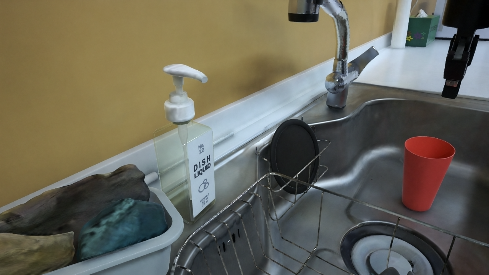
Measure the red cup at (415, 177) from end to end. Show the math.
Physical span ≈ 16.5 cm
Endpoints: (404, 204), (434, 137)
Span in the image = √((434 - 404)² + (204 - 137)²) = 73 px
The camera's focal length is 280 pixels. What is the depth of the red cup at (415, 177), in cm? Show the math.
Depth = focal length · physical span / span in the image = 280 · 16.5 / 73 = 63.3 cm
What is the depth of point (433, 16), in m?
1.30
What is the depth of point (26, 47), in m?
0.31
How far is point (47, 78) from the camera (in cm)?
33.5
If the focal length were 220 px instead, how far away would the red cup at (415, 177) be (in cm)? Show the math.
Depth = focal length · physical span / span in the image = 220 · 16.5 / 73 = 49.7 cm
